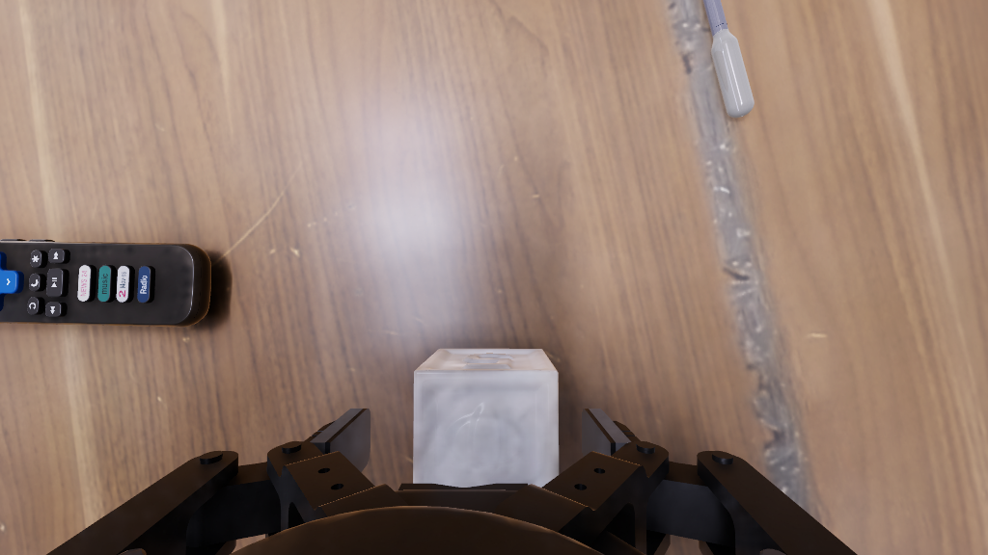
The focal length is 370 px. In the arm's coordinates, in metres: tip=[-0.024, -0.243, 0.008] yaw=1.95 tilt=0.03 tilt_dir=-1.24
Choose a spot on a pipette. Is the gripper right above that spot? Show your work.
Pipette: pixel (727, 62)
Going straight down, the gripper lands at: (481, 402)
Error right in the image: about 0.121 m
Error up in the image: about 0.171 m
Image right, in the arm's axes = (cos(yaw), sin(yaw)) = (cos(1.95), sin(1.95)) = (-0.370, 0.929)
Image up, in the arm's axes = (-sin(yaw), cos(yaw)) = (-0.929, -0.370)
Move = error right * image right + error up * image up = 0.121 * (-0.370, 0.929) + 0.171 * (-0.929, -0.370) = (-0.204, 0.049) m
Target = tip + move = (-0.024, -0.243) + (-0.204, 0.049) = (-0.228, -0.194) m
Distance to move = sqrt((-0.204)^2 + 0.049^2) = 0.210 m
Lined up (within 0.02 m)? 0.210 >= 0.02, so no
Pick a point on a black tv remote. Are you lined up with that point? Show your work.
Black tv remote: pixel (63, 296)
Going straight down, the gripper lands at: (481, 402)
Error right in the image: about -0.199 m
Error up in the image: about 0.055 m
Image right, in the arm's axes = (cos(yaw), sin(yaw)) = (cos(1.95), sin(1.95)) = (-0.370, 0.929)
Image up, in the arm's axes = (-sin(yaw), cos(yaw)) = (-0.929, -0.370)
Move = error right * image right + error up * image up = -0.199 * (-0.370, 0.929) + 0.055 * (-0.929, -0.370) = (0.023, -0.205) m
Target = tip + move = (-0.024, -0.243) + (0.023, -0.205) = (-0.001, -0.448) m
Distance to move = sqrt(0.023^2 + (-0.205)^2) = 0.206 m
Lined up (within 0.02 m)? 0.206 >= 0.02, so no
